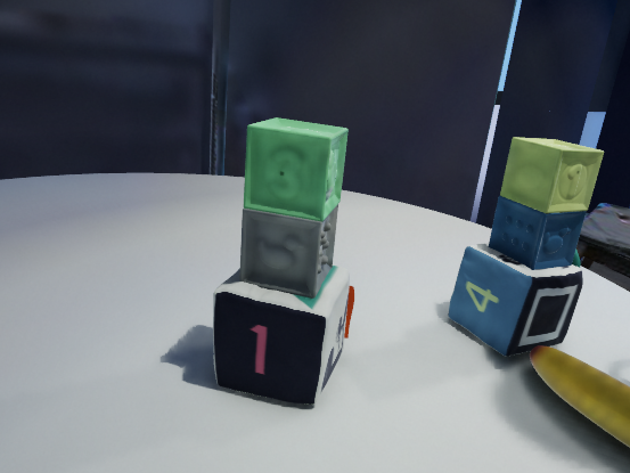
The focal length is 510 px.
The estimated depth of the surface at <386, 441> from the camera is 332 mm.
Depth-wise, of the lime green block near <528, 177> and the surface at <169, 170>, the nearer is the lime green block near <528, 177>.
From where the picture was taken, the soft block near <258, 348> is about 348 mm away.
In camera coordinates, the blue block near <522, 234> has a depth of 440 mm.
Going straight from the lime green block near <528, 177> to the blue block near <522, 234> covers 50 mm.
The surface at <410, 348> is farther from the camera than the surface at <1, 465> by 152 mm.
